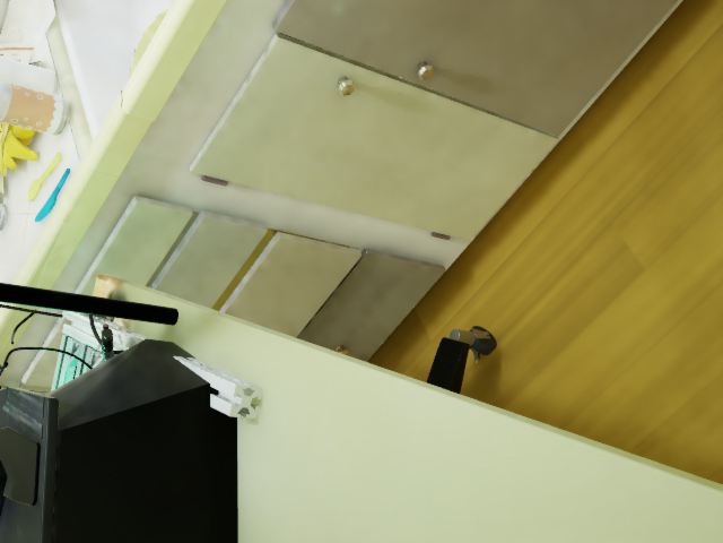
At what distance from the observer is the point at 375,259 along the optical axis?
203.6 centimetres

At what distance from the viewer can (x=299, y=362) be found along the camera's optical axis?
3.857 feet

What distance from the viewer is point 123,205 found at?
1.719m

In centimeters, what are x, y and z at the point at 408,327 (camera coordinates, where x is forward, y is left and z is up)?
(236.5, -10.8, -12.9)

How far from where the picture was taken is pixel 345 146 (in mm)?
1788

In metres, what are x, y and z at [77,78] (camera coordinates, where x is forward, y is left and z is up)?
(1.797, 0.498, 0.338)

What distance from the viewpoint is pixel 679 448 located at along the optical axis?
70.09 inches

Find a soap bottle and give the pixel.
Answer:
[31,101]

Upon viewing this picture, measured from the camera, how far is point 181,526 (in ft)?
3.875

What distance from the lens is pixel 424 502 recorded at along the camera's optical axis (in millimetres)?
987

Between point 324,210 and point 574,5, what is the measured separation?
57.2 centimetres

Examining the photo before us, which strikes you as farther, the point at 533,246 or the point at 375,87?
the point at 533,246

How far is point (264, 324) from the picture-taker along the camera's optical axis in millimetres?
2050

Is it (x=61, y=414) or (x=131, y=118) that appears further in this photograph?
(x=131, y=118)

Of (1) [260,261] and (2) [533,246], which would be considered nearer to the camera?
(1) [260,261]

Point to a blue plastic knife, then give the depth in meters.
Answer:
(53, 197), 1.721 meters

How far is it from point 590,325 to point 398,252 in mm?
407

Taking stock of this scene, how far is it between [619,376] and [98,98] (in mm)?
1061

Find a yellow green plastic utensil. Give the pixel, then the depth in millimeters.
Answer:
(36,182), 1790 millimeters

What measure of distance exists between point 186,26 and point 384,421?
28.11 inches
